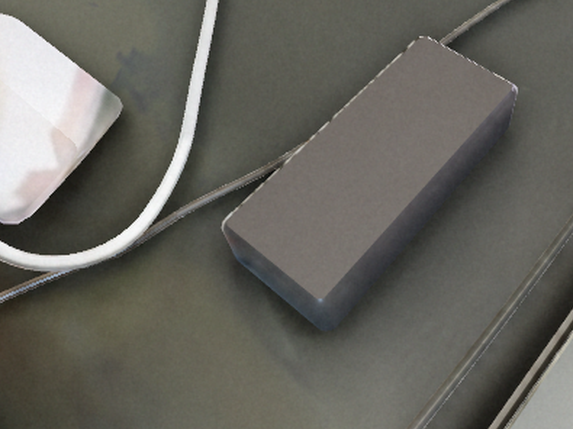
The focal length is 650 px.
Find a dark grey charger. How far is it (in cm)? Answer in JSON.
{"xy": [430, 102], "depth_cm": 22.7}
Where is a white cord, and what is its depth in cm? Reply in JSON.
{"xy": [200, 61], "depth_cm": 26.8}
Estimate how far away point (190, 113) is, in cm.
25.3
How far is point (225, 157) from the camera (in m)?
0.246
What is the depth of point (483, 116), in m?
0.223
